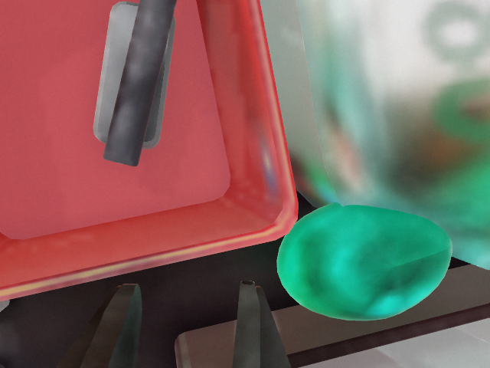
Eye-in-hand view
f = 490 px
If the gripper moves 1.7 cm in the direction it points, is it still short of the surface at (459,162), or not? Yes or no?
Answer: Yes
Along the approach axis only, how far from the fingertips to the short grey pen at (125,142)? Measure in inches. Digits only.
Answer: 2.2
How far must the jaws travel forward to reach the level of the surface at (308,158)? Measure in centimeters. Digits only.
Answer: 5.7
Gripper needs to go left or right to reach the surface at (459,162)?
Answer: right
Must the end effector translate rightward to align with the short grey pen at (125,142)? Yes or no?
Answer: No
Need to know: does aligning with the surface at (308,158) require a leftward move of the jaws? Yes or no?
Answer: No
